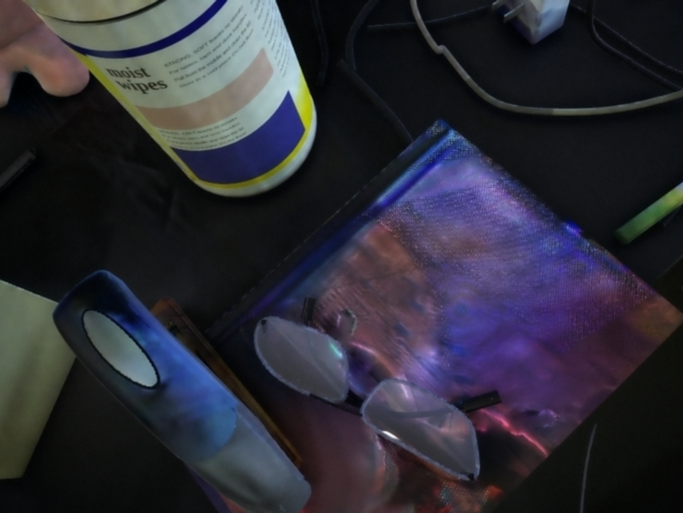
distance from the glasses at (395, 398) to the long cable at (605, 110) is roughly 237 mm
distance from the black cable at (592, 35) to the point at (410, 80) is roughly 120 mm
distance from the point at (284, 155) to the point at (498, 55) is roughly 171 mm
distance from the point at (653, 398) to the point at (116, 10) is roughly 1036 mm
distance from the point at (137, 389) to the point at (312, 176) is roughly 208 mm
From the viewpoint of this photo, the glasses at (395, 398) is 284 mm away.
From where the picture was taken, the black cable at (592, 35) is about 356 mm away.
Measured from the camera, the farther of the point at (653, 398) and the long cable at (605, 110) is the point at (653, 398).
